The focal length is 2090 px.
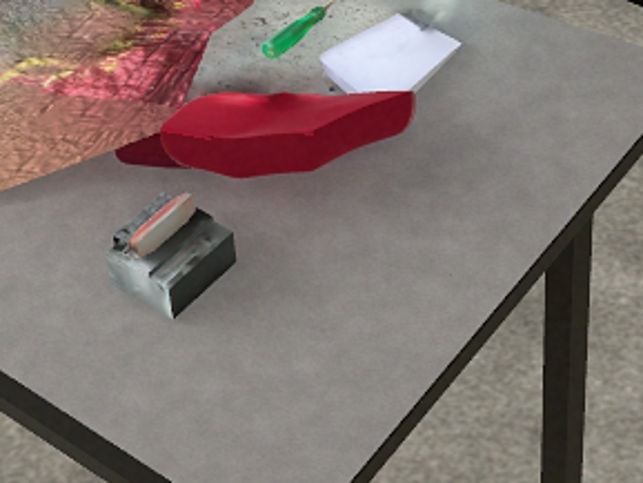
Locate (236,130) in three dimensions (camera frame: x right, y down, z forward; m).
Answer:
(-0.091, -0.120, 2.266)

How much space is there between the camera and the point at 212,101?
2.323m

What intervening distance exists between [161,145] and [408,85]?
29.0 cm

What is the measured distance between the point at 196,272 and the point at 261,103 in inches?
9.51

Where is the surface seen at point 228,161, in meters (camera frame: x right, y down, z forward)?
(-0.100, -0.086, 2.254)

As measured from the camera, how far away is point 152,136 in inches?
91.54

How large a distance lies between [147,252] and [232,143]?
166 millimetres

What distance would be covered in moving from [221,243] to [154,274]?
0.079 m

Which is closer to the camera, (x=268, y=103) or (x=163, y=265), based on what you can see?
(x=163, y=265)

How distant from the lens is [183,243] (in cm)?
217.2

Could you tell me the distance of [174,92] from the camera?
2360 mm

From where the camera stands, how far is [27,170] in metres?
2.317

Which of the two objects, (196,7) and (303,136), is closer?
(303,136)

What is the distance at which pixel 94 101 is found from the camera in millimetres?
2380

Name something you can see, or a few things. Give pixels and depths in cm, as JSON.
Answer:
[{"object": "grey blocky component", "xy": [159, 270], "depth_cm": 215.5}, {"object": "red angular block", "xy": [314, 123], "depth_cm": 224.3}, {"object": "white flat slab", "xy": [412, 45], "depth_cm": 242.8}]

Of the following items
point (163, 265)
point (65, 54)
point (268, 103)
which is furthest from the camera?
point (65, 54)

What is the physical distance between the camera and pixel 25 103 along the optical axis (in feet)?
7.877

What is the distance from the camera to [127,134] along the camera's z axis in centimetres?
232.7
